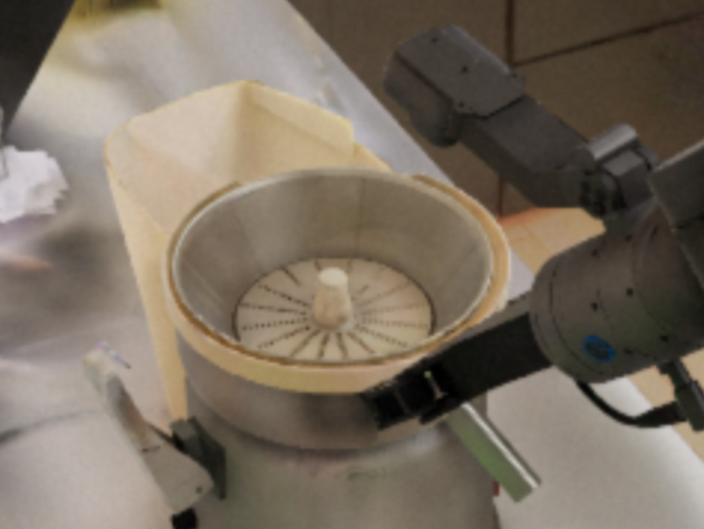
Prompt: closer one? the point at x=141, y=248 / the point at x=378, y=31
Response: point at x=141, y=248

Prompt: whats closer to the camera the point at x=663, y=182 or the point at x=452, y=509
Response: point at x=663, y=182

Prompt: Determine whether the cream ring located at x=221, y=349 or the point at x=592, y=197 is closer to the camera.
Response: point at x=592, y=197

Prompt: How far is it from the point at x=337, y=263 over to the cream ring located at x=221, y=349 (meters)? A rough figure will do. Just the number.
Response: 0.15

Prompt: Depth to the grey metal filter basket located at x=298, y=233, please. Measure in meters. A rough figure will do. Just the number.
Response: 1.12

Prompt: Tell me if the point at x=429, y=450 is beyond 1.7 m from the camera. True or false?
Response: False

